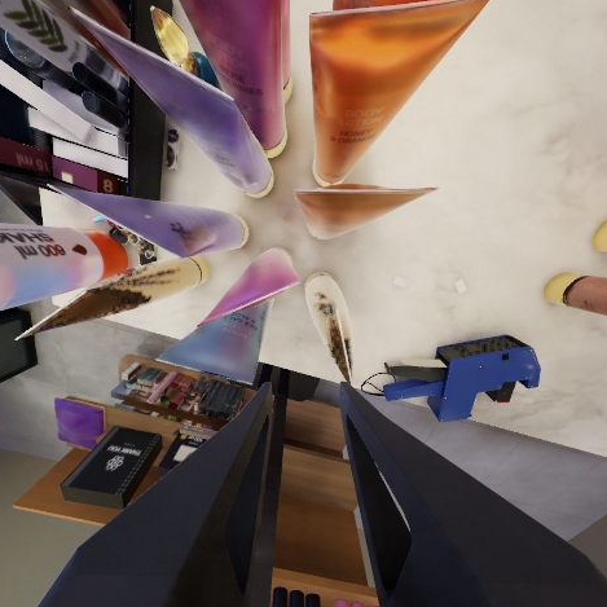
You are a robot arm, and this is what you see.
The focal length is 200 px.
farther target (the cream lotion tube located at column 329, row 322, the blue labeling gun located at column 498, row 368) = The blue labeling gun.
farther target (the spot at column 139, row 58, the spot at column 456, row 482) = The spot at column 139, row 58.
farther target (the spot at column 52, row 484, the orange lotion tube located at column 369, row 45) = The spot at column 52, row 484.
farther target (the spot at column 135, row 176, the spot at column 254, row 473) = The spot at column 135, row 176.
farther target (the spot at column 128, row 66, the spot at column 118, row 104) = The spot at column 118, row 104.
